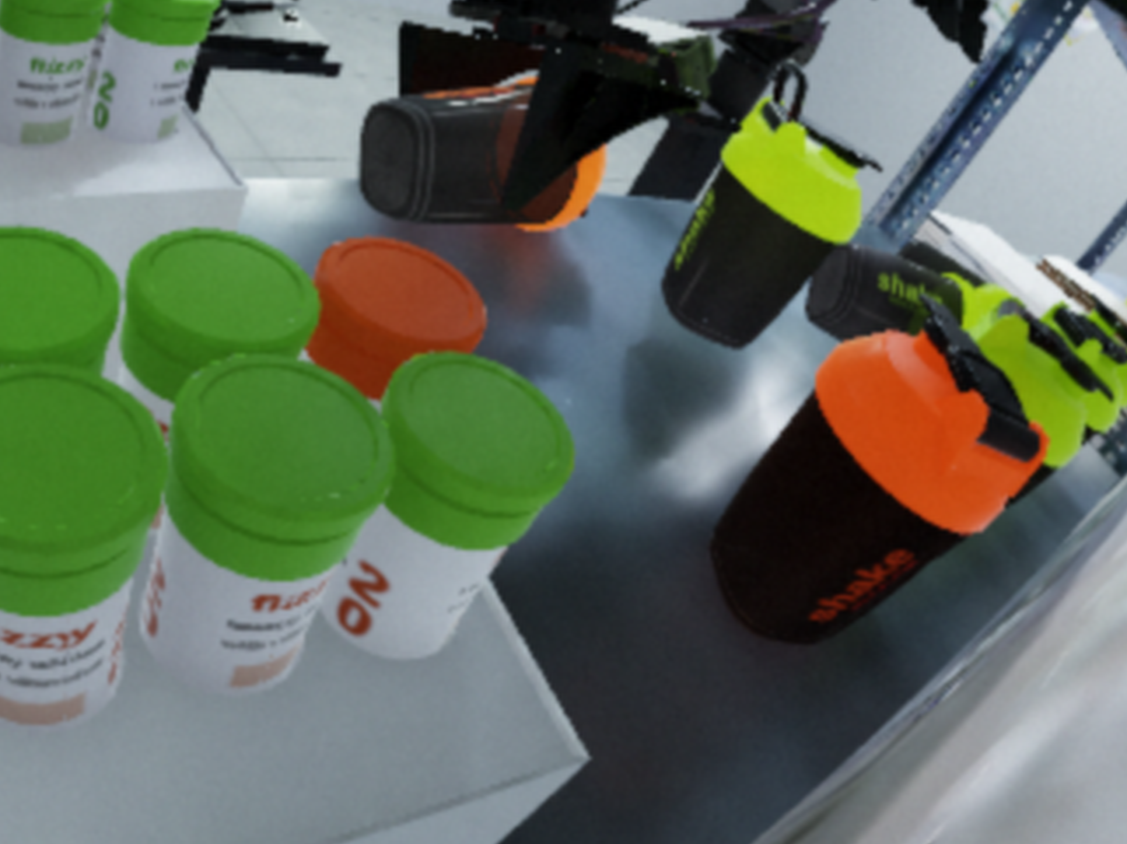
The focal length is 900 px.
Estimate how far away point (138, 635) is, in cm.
14.1
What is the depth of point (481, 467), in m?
0.134
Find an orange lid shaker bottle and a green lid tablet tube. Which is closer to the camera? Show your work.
Orange lid shaker bottle: at (796, 586), depth ≈ 32.7 cm
Green lid tablet tube: at (232, 509), depth ≈ 11.0 cm
Compare the depths: 11.0 < 32.7
Closer to the camera: green lid tablet tube
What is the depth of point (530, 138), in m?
0.391
